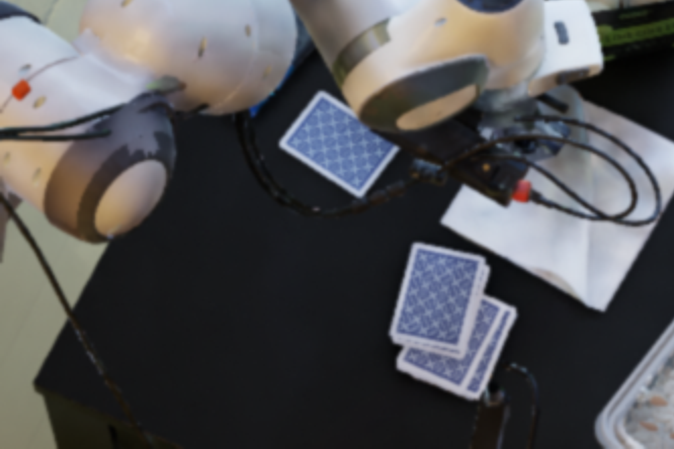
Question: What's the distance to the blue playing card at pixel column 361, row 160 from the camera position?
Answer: 4.52m

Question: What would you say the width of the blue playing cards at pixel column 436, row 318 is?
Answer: 0.06m

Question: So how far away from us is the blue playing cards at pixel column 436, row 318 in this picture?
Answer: 4.45m

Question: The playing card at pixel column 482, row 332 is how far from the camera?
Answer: 4.45m

